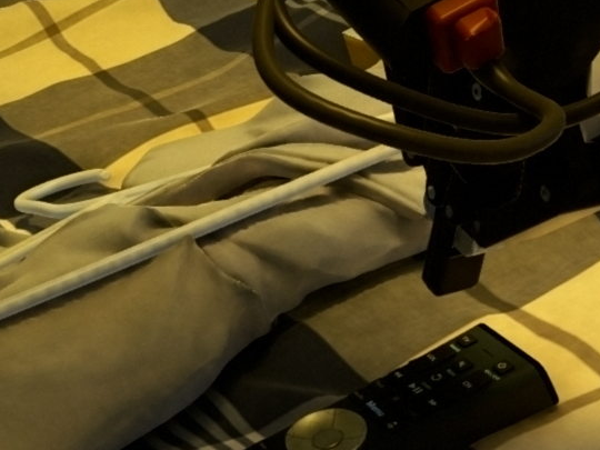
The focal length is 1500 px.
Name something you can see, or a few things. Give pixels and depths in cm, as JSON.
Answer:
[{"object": "remote", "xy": [406, 415], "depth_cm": 59.7}]

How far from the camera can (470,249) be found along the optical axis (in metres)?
0.557

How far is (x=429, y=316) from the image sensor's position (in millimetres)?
694

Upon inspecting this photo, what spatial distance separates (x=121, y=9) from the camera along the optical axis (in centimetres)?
110.6

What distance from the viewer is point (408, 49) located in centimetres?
40.4

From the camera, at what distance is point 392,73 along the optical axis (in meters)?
0.573

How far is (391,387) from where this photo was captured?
24.20 inches

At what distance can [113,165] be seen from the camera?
2.949ft

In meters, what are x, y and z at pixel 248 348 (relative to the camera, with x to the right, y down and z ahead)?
(-0.024, 0.057, 0.698)

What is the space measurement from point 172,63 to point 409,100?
0.674 meters

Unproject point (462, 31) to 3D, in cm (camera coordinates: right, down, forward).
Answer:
(4.3, -5.0, 39.3)

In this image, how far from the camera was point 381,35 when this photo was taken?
0.404 meters

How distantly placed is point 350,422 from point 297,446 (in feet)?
0.078
